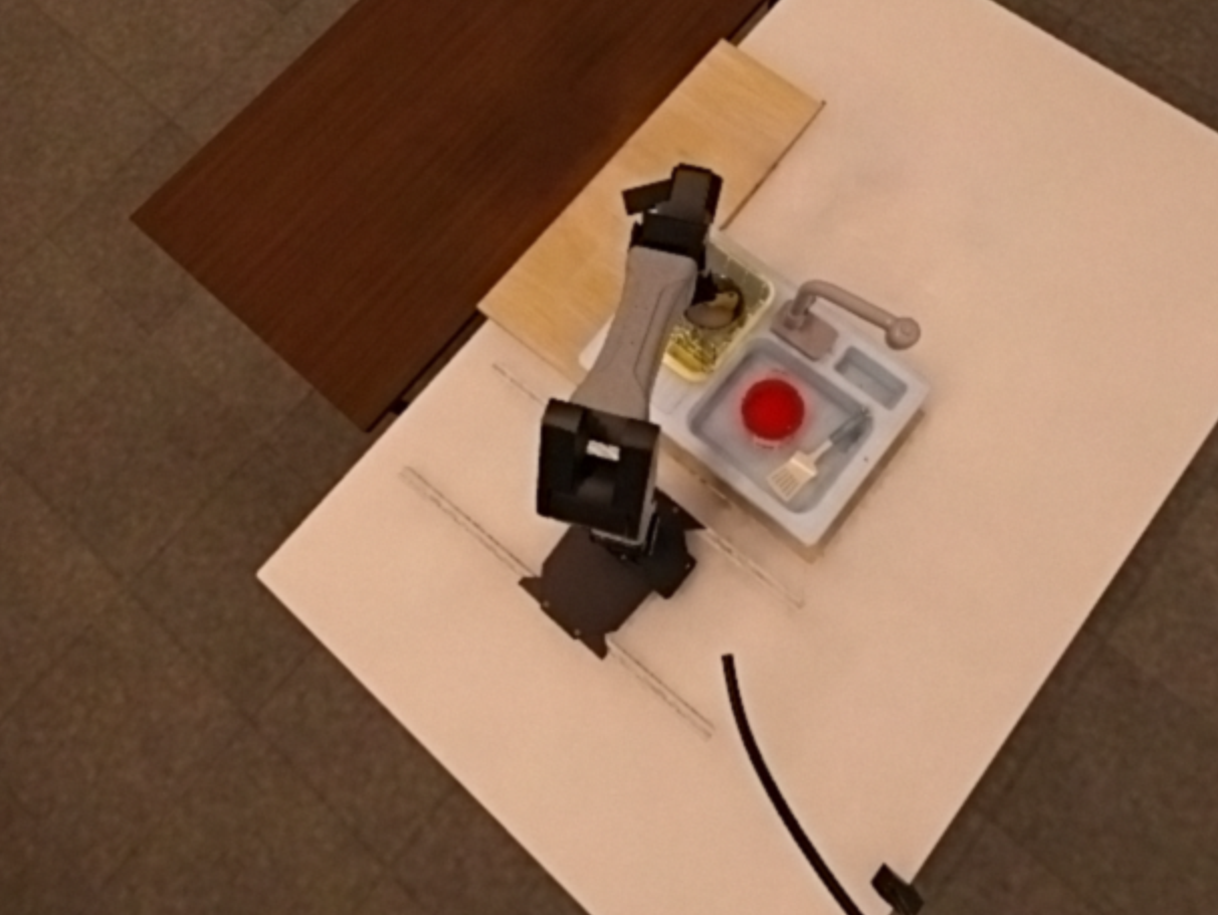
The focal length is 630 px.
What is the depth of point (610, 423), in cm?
50.4
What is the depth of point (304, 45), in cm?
203.5
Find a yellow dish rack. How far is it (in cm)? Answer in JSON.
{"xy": [672, 362], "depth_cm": 87.0}
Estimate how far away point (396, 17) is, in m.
1.172
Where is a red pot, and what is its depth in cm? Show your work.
Location: (764, 401)
Edge pixels: (749, 387), (794, 432)
Span in pixels = √((794 - 749)² + (432 - 387)²) = 64 px
Actual span ≈ 9.4 cm
Depth = focal length · actual span / span in pixels = 630 · 9.4 / 64 = 92.5 cm
